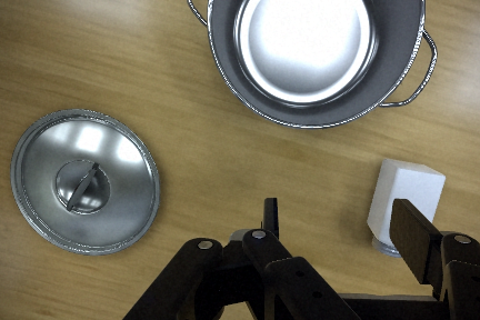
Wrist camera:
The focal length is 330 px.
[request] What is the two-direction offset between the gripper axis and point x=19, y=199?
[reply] 23.4 cm to the left / 3.6 cm down
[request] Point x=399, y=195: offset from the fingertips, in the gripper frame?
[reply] 5.8 cm to the right / 1.5 cm down / 6.2 cm forward
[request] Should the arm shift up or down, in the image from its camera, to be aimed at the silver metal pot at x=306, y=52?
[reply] up
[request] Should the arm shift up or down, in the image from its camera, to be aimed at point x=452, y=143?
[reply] up
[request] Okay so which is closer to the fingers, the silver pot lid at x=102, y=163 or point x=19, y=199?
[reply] the silver pot lid at x=102, y=163
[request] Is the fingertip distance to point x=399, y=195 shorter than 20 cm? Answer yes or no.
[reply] yes
